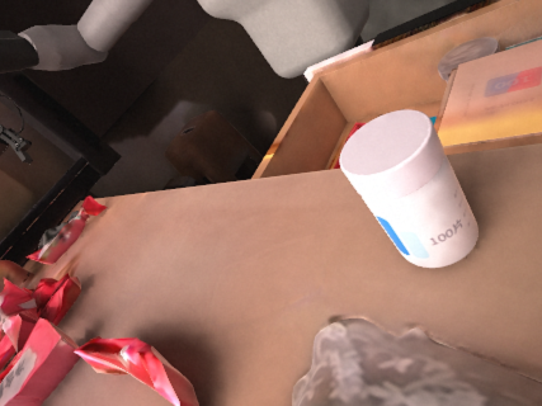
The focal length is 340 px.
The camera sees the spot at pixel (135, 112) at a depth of 1.699 m.
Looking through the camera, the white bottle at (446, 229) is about 0.176 m away.
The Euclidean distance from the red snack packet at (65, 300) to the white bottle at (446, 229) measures 0.497 m.
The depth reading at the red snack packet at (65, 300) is 0.472 m.
